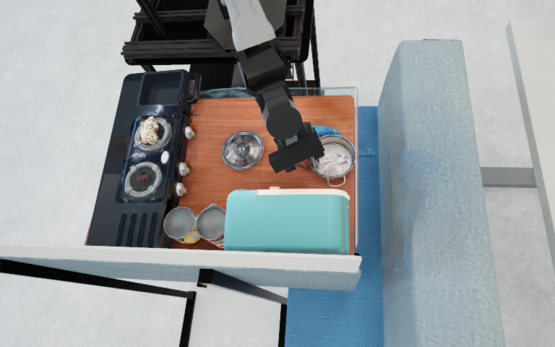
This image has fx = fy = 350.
the spot at column 327, row 222 observed depth (cm):
56
real distance the spotted toy located at column 150, row 137 to the silver pot located at column 337, row 158 (cm):
41
distance from camera to the yellow can located at column 181, row 225 (cm):
71
the spotted toy located at column 150, row 137 depth estimate (cm):
78
depth of the silver lid located at column 243, row 149 (cm):
80
the spot at column 253, row 288 behind the spot at column 317, row 283 (depth) (cm):
14
